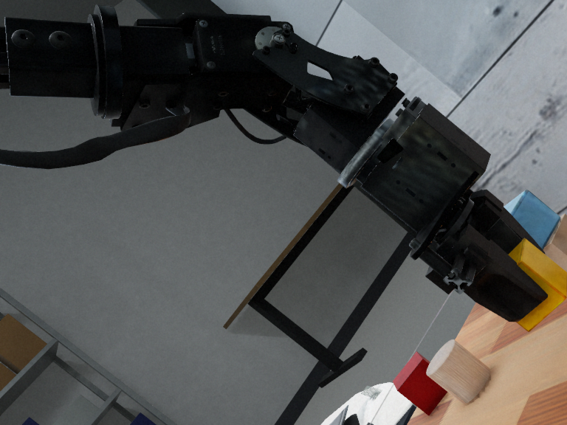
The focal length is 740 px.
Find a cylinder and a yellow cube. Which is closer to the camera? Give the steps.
Cylinder: at (460, 370), depth ~ 45.9 cm
Yellow cube: at (526, 257), depth ~ 36.1 cm
Compare the depths: 36.1 < 45.9
Answer: yellow cube
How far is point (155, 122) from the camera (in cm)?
30.5
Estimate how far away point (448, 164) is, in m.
0.346
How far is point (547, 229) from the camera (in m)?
0.448
